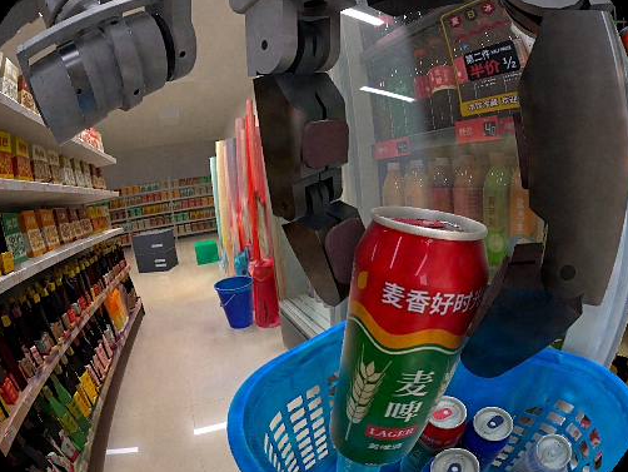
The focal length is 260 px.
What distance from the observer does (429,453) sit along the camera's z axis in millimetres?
229

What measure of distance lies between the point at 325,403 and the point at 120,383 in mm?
1444

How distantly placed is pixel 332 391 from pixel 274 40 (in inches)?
38.81

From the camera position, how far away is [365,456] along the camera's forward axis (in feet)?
0.39

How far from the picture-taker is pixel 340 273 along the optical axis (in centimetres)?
13.1

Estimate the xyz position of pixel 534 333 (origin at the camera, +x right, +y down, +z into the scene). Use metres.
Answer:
(0.072, 0.032, 0.060)

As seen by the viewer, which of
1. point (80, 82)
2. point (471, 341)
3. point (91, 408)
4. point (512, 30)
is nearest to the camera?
point (471, 341)

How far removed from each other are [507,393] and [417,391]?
283mm

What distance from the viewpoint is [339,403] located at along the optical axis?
129 millimetres

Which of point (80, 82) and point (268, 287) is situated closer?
point (80, 82)

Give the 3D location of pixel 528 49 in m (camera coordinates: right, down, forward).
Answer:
(0.259, -0.226, 0.180)

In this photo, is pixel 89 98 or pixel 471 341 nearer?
pixel 471 341

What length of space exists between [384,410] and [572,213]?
11.4cm

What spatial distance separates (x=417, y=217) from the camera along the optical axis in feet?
0.44

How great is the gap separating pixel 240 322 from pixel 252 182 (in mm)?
955

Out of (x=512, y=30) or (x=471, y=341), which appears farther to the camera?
(x=512, y=30)

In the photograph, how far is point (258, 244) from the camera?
170.4 centimetres

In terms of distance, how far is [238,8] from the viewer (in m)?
0.09

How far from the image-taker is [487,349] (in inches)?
3.00

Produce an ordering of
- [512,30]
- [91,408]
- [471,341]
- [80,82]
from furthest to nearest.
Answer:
[91,408] → [512,30] → [80,82] → [471,341]

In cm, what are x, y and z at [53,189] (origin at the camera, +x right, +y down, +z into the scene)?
(-112.8, -20.1, 71.4)

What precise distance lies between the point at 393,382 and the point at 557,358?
11.28 inches

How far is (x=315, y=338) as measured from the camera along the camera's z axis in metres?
0.30
